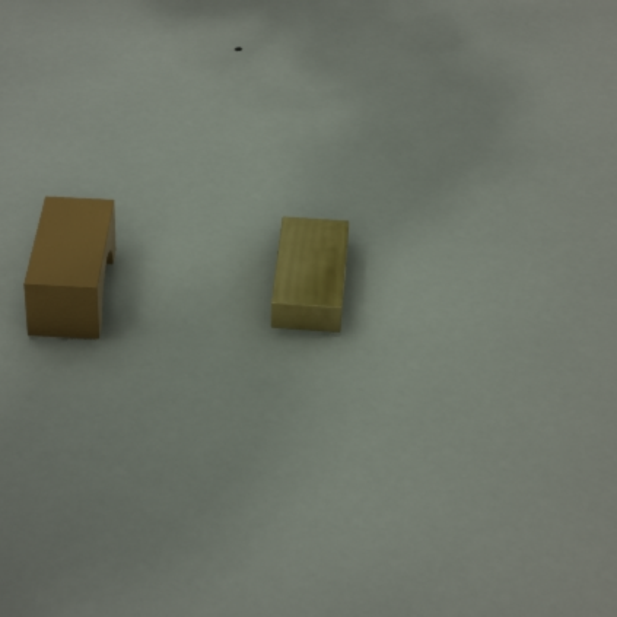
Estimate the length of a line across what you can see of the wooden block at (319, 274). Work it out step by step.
Actual span ≈ 2.8 cm
Opposite edges: (275, 271), (345, 277)
Apparent span = √((345 - 275)² + (277 - 271)²) = 70 px
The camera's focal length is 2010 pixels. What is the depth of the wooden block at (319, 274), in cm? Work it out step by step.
Depth = focal length × actual span / apparent span = 2010 × 2.8 / 70 = 80.4 cm
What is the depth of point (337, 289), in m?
0.803
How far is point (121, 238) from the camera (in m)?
0.849
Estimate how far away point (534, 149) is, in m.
0.909
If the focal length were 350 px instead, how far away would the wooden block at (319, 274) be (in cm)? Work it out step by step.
Depth = focal length × actual span / apparent span = 350 × 2.8 / 70 = 14.0 cm
